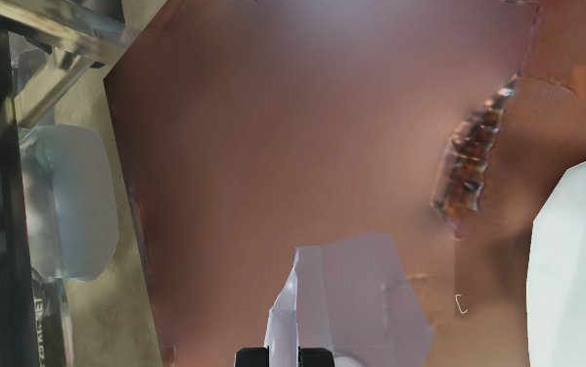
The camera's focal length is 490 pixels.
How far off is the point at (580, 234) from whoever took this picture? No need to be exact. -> About 10 inches.
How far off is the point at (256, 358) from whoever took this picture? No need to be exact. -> About 5 inches.
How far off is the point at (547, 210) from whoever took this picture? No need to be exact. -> About 10 inches.
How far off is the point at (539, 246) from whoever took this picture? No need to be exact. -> About 10 inches.
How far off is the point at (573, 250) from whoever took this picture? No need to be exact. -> About 10 inches.
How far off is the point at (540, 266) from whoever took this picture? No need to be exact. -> About 10 inches.
